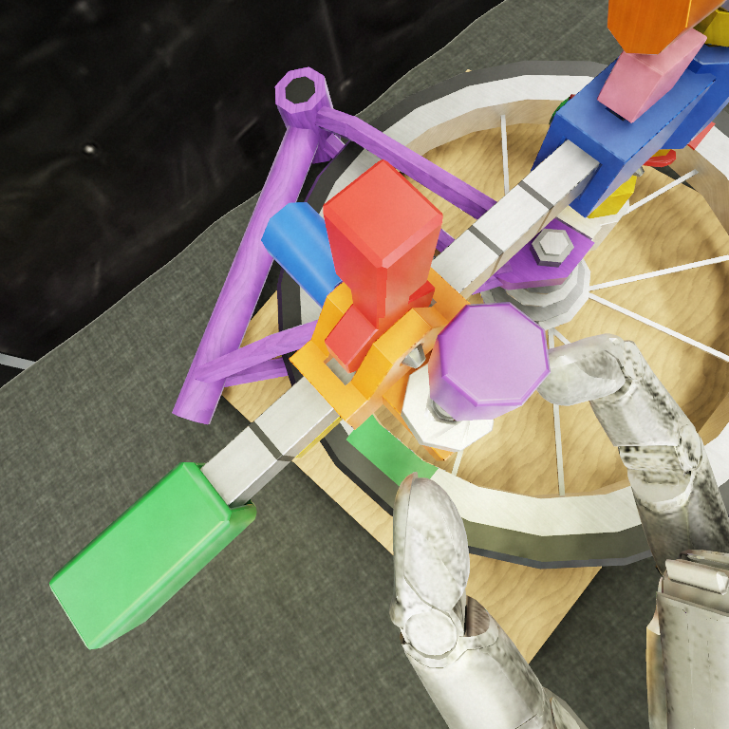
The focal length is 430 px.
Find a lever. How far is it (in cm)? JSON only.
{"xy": [380, 216], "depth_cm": 5.7}
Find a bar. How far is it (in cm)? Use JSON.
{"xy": [510, 223], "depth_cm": 11.8}
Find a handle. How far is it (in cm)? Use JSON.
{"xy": [157, 533], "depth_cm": 10.1}
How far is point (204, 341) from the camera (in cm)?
23.9
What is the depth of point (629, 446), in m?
0.123
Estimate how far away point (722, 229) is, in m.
0.253
